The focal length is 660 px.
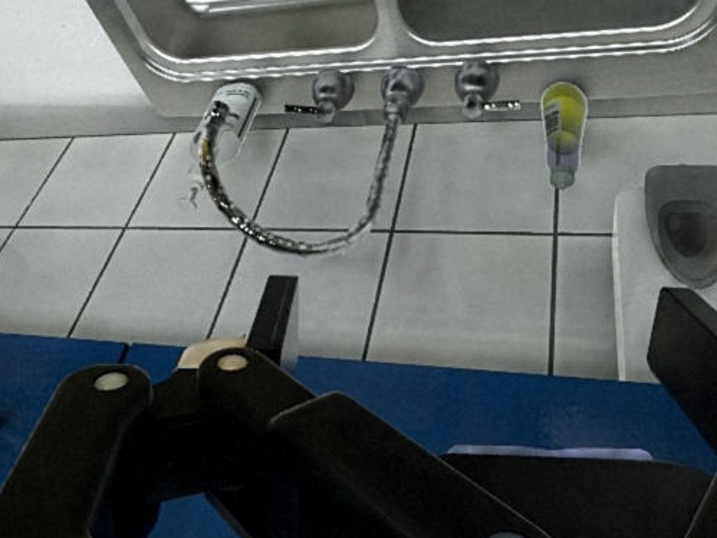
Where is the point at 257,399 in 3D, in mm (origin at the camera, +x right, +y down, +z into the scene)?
(-15, 20, 102)

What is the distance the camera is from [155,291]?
88.3cm

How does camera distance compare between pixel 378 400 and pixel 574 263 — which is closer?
pixel 378 400

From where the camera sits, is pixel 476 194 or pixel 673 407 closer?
pixel 673 407

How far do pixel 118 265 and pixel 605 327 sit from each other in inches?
25.29

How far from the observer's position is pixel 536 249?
77.4cm

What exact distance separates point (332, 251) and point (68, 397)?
61.4 centimetres

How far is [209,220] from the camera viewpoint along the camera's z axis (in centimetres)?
93.7

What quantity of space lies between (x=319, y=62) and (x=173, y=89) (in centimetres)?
24.6

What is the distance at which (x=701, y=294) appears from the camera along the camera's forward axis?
0.587 metres

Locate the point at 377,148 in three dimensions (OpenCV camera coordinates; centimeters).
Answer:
(2.7, -17.3, 94.0)

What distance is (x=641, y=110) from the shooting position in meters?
0.851

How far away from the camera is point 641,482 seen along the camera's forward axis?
0.300 ft

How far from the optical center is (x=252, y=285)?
0.848m

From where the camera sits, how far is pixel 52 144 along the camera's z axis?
3.758 ft

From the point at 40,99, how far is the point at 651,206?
3.123 feet

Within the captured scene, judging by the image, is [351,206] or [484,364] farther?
[351,206]
